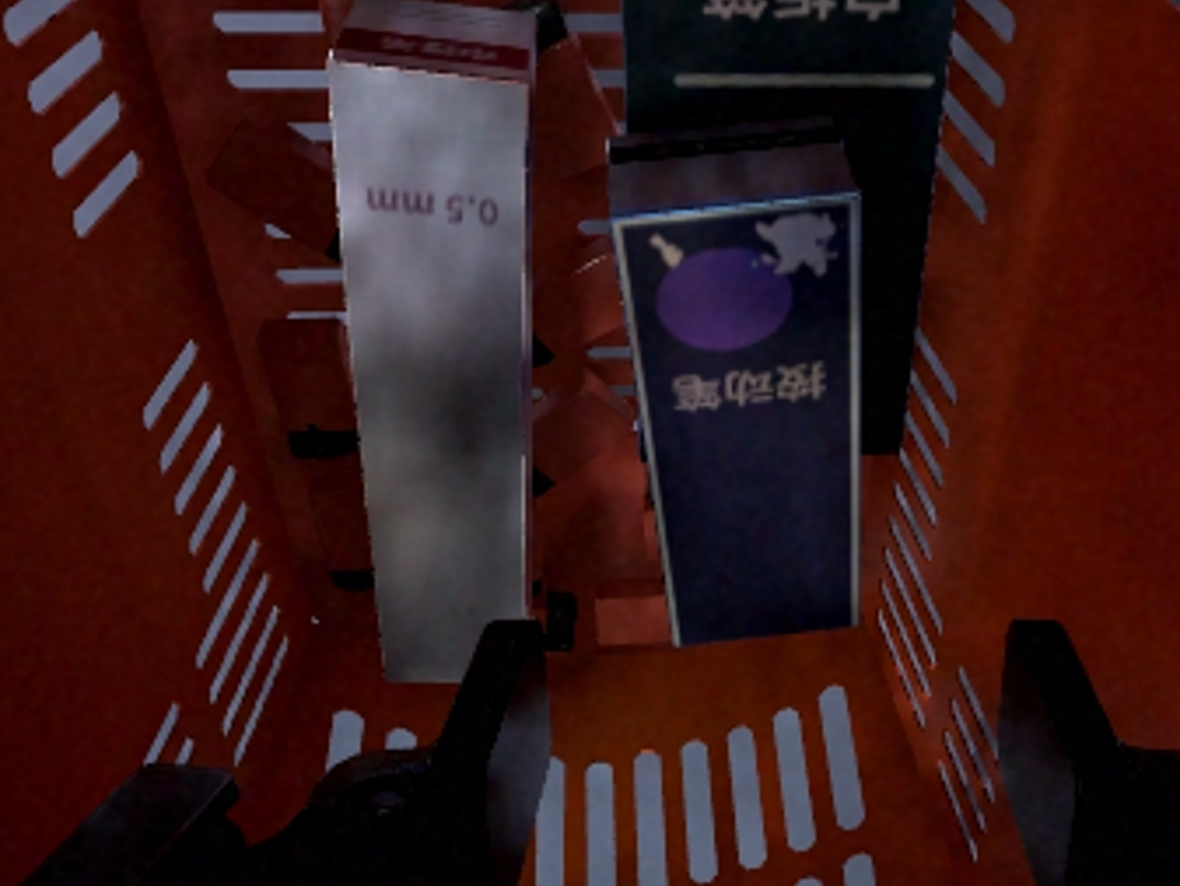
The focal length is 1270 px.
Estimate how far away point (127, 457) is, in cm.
30.6
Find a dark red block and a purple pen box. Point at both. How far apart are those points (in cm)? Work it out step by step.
Dark red block: at (285, 159), depth ≈ 32.0 cm
Purple pen box: at (758, 425), depth ≈ 29.9 cm
Gap across the image ≈ 13.7 cm
Depth gap = 32.0 − 29.9 = 2.1 cm
Total distance = √(gap across the image² + depth gap²) = √(13.7² + 2.1²) = 13.9 cm
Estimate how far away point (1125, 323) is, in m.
0.247
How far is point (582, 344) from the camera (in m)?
0.364
